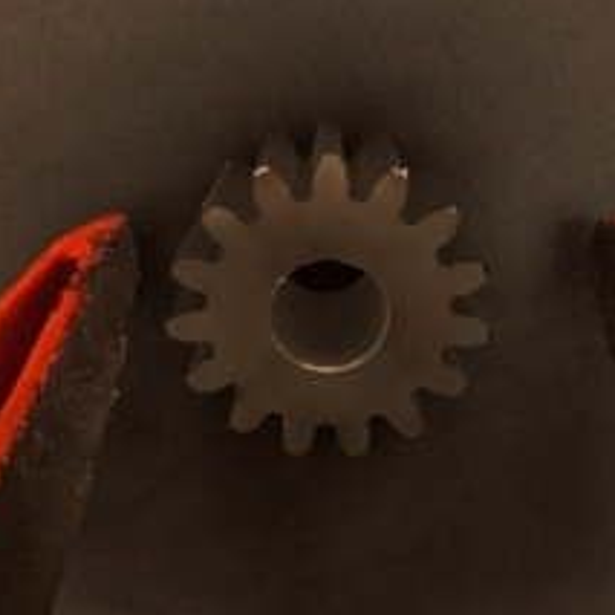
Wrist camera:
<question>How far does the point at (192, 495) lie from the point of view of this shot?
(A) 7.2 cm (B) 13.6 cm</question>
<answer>(B) 13.6 cm</answer>
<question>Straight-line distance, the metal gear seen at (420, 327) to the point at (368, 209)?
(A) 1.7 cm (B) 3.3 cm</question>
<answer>(A) 1.7 cm</answer>
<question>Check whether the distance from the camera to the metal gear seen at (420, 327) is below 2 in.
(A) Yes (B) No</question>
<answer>(B) No</answer>
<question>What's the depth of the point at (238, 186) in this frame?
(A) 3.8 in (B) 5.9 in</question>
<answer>(A) 3.8 in</answer>
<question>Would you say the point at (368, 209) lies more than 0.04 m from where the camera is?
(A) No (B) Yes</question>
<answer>(B) Yes</answer>
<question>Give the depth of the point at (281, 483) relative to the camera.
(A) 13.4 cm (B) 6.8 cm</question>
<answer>(A) 13.4 cm</answer>
